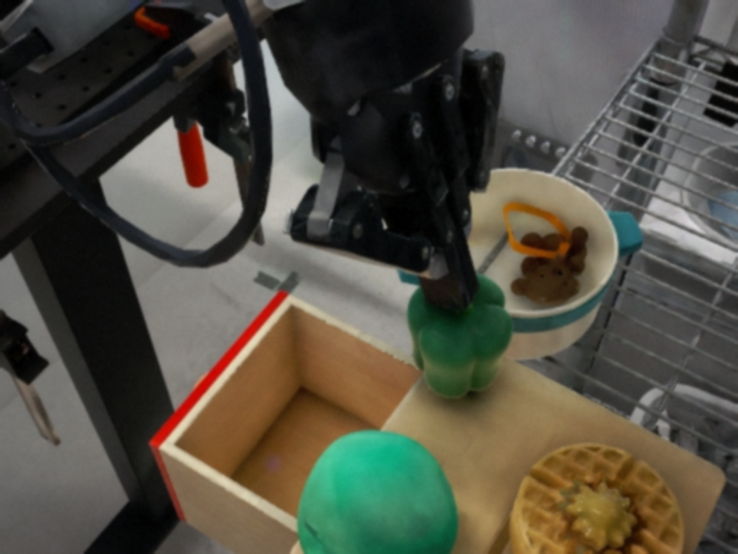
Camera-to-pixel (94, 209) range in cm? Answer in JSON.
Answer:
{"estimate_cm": 28.3}
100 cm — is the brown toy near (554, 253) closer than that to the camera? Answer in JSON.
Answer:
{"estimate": true}
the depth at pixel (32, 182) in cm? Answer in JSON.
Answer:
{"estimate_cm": 64.2}
